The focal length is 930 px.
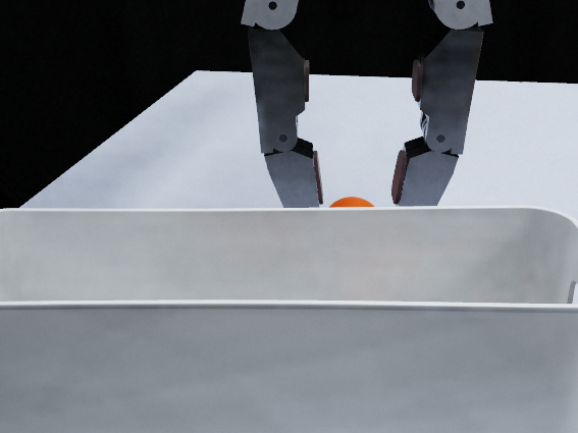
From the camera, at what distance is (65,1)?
76.73 inches

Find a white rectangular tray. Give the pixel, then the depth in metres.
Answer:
[274,390], 0.362 metres

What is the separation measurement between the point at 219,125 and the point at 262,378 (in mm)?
566

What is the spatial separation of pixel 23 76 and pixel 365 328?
1843 millimetres

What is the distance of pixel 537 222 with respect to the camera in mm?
431

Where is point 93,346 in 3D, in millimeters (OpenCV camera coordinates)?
(-75, 50, 355)

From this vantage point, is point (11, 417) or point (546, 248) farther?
point (546, 248)

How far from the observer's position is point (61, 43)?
198.6 centimetres

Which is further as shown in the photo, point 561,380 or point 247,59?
point 247,59

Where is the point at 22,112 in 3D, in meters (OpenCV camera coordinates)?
(-0.607, -0.237, 2.087)

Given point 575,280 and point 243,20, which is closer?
point 575,280

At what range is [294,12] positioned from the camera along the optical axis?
1.773 ft

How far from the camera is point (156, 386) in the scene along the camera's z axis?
362 millimetres

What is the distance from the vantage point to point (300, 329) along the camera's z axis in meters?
0.351

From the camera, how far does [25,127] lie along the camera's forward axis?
6.882ft

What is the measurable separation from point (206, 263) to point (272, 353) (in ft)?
0.315

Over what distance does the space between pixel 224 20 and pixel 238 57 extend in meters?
0.082

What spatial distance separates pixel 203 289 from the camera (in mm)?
445
